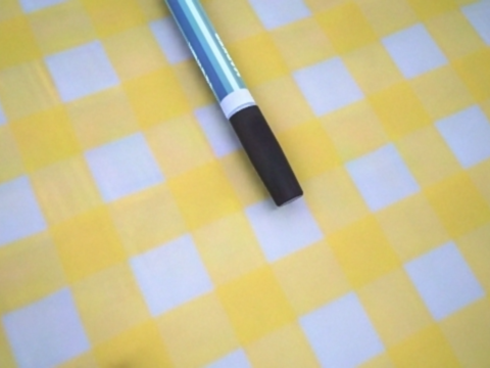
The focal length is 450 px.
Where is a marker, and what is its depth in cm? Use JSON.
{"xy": [203, 37], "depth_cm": 21.6}
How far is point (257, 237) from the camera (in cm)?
20.4
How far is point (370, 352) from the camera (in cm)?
19.3
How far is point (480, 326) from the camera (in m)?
0.20
